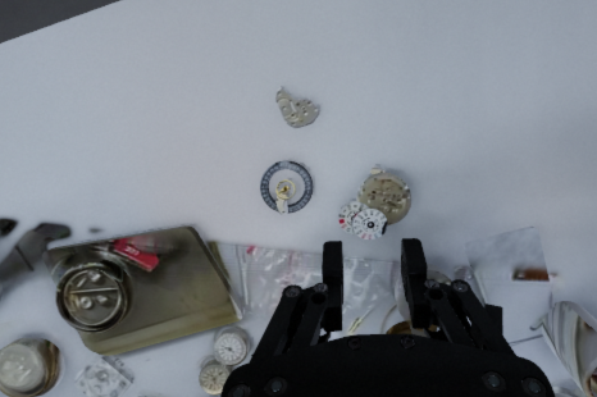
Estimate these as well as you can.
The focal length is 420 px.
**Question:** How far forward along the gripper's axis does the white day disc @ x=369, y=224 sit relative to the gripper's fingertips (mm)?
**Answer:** 25 millimeters

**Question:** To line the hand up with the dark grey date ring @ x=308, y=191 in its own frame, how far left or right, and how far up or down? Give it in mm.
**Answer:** left: 30 millimeters, then up: 14 millimeters

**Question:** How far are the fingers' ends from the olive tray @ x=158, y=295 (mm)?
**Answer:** 109 millimeters

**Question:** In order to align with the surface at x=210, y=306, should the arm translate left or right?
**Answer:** left

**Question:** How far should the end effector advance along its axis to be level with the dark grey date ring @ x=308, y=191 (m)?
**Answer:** 0.034 meters

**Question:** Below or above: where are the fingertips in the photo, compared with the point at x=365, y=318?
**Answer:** above

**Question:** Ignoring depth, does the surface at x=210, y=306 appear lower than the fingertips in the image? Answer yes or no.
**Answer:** yes

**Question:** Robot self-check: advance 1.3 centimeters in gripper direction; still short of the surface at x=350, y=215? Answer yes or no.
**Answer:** yes

